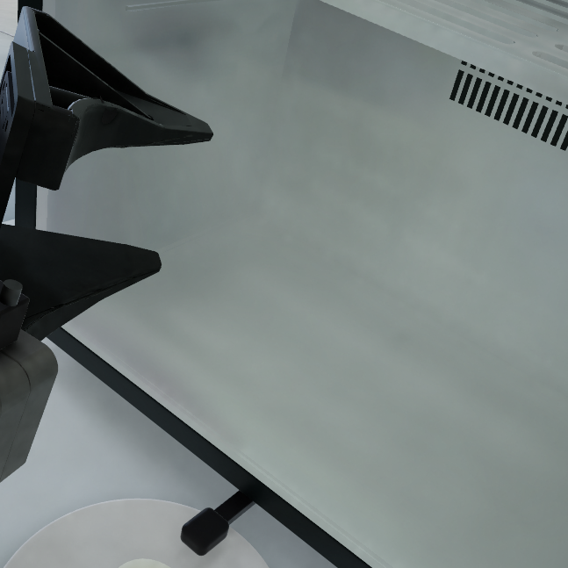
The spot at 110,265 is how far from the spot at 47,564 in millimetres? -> About 204 millimeters, straight-line.
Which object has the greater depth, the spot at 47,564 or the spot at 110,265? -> The spot at 47,564 is the farther one.
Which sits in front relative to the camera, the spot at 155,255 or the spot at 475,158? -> I'd say the spot at 155,255.
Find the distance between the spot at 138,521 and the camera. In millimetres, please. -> Looks like 474 millimeters.
